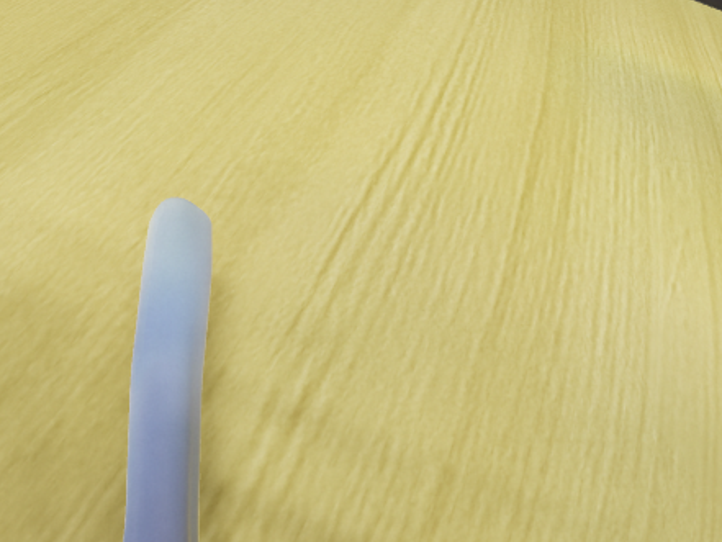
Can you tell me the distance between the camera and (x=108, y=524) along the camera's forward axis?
0.132 m

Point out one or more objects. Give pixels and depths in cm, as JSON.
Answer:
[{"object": "pale blue toothbrush", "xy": [161, 383], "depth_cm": 11.4}]

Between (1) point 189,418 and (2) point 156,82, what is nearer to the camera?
(1) point 189,418

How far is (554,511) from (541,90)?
193 millimetres

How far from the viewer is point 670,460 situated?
167 millimetres

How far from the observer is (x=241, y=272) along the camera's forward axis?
0.190 metres

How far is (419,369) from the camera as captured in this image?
0.176m

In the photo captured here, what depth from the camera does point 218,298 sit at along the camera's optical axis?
0.182 m

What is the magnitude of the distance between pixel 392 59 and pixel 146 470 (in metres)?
0.228

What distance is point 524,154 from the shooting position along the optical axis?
254 mm

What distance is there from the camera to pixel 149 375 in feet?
0.377

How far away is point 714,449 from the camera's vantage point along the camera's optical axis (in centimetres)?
17.2

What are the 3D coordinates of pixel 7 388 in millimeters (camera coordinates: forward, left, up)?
(149, 81, -29)

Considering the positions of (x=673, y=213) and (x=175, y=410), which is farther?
(x=673, y=213)

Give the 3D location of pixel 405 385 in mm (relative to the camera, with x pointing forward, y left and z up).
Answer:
(172, -11, -28)

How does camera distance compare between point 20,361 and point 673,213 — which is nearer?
point 20,361

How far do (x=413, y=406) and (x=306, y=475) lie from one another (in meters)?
0.032

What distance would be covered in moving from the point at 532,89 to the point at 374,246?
0.132 m
